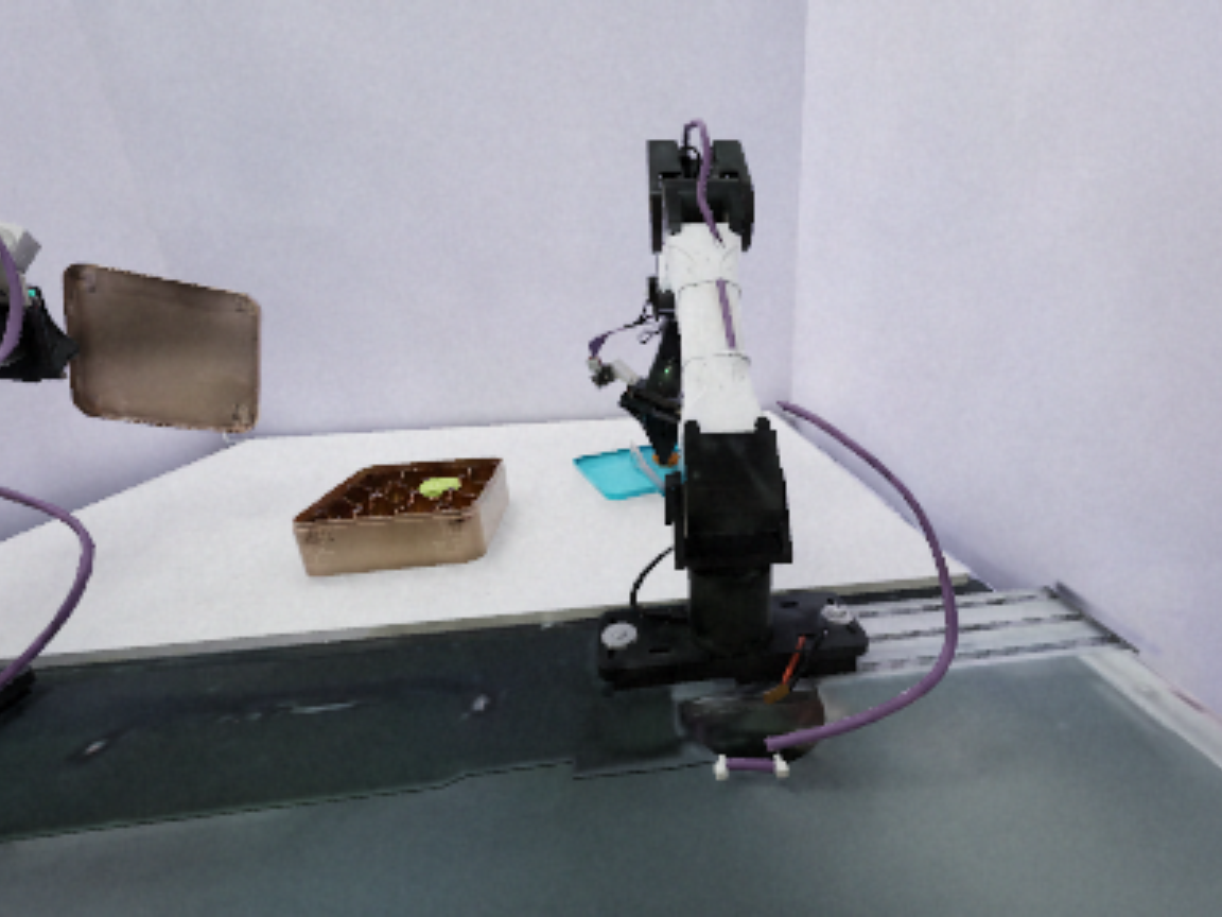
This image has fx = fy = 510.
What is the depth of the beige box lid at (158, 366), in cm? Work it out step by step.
Actual size: about 19.2 cm
Edge pixels: (154, 426), (166, 277)
Size in pixels = sqrt((166 - 154)^2 + (426 - 277)^2) = 149 px
Distance from the camera = focal length * actual size / size in pixels = 510 * 19.2 / 149 = 65.7 cm
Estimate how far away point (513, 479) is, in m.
0.782
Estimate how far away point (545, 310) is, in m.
1.047
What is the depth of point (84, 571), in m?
0.303
